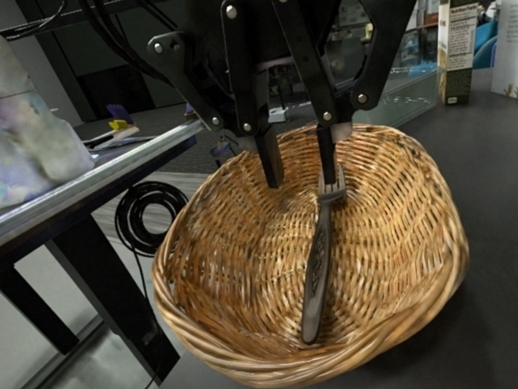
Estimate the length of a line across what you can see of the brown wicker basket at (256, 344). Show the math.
True size ~ 14.8 cm
Edge pixels: (171, 327), (445, 182)
Apparent size = sqrt((445 - 171)**2 + (327 - 182)**2) = 310 px
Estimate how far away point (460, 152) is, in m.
0.279
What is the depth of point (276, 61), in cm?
13.6
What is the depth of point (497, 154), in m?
0.262
